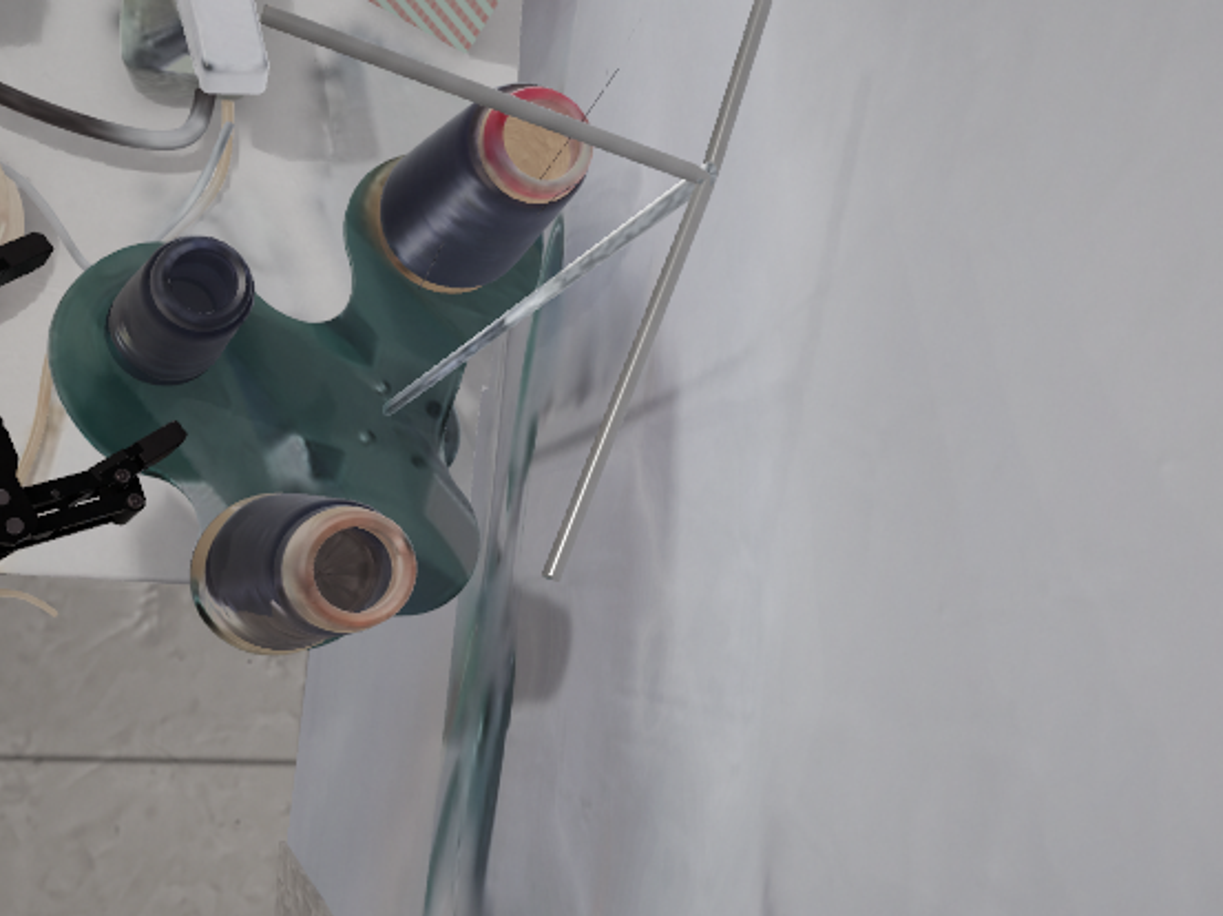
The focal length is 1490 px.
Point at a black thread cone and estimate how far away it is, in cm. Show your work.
Location: (184, 337)
Endpoints: (133, 274), (226, 344)
Apparent size = sqrt((226 - 133)**2 + (344 - 274)**2) = 116 px
True size ~ 4.2 cm
Distance = focal length * true size / apparent size = 1490 * 4.2 / 116 = 53.9 cm
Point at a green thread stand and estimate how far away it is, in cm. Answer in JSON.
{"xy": [396, 381], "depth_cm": 70.0}
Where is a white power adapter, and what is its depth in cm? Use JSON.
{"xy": [237, 58], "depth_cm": 68.4}
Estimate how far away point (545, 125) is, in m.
0.31
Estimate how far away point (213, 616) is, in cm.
63.5
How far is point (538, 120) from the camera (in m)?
0.30
